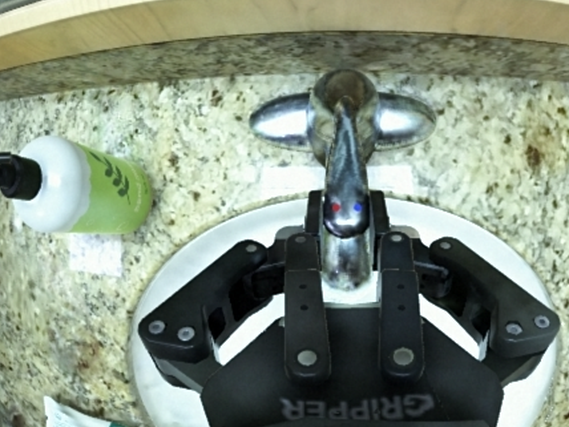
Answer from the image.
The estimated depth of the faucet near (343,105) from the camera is 19 centimeters.
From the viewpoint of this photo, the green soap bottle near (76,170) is 22 centimeters away.
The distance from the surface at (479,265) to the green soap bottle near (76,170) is 23 centimeters.
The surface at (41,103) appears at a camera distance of 36 centimeters.
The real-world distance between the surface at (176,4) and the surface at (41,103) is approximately 26 centimeters.
